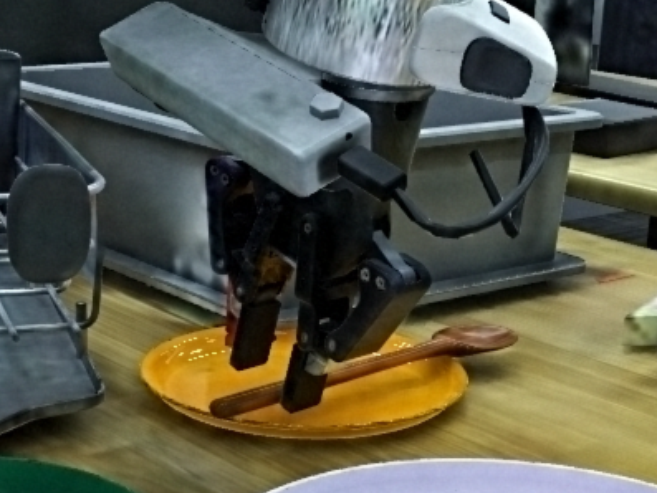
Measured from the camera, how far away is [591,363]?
2.914ft

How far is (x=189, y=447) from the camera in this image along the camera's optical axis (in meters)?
0.727

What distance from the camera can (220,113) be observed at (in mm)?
598

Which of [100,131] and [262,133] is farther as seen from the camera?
[100,131]

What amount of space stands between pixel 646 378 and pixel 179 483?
0.312m

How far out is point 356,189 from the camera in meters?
0.671

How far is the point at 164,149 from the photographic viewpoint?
965 mm

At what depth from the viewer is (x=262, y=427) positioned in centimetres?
73.3

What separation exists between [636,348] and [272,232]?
12.02 inches

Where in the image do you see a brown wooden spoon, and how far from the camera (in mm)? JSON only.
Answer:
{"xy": [474, 338], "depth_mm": 869}

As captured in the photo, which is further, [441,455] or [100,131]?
[100,131]

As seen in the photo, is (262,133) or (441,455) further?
(441,455)

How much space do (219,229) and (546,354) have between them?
25.2 centimetres

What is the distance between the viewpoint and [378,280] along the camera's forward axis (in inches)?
26.52

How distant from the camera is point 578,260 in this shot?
3.492 feet

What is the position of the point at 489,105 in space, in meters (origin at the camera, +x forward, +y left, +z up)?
(1.106, -0.117, 0.103)

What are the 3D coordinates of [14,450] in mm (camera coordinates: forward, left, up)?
(713, 152, -99)

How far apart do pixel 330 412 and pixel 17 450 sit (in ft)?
0.539
